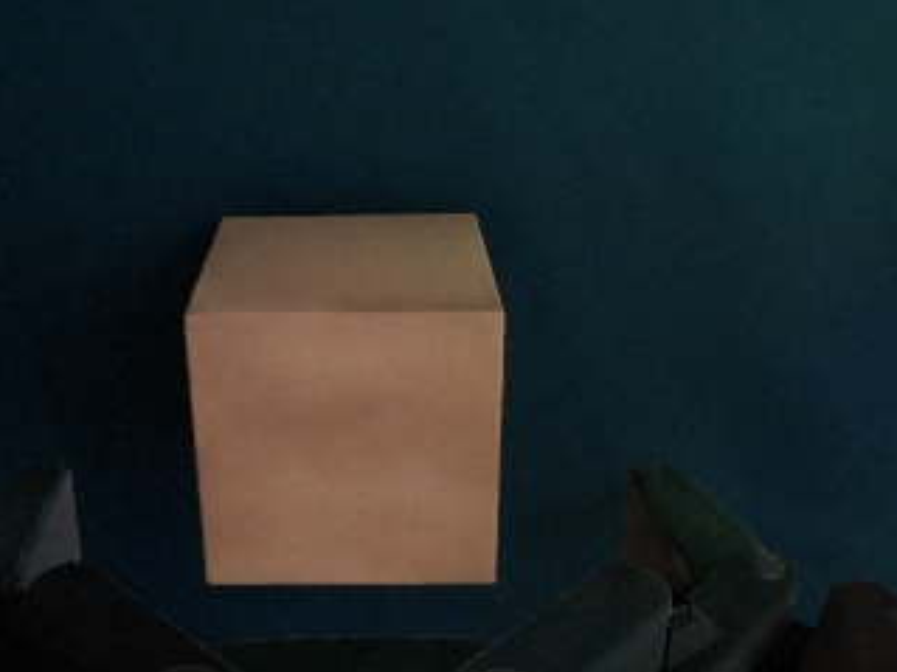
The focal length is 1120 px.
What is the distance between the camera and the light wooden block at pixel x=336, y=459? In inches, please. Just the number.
8.5
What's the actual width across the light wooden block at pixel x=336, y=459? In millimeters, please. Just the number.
58
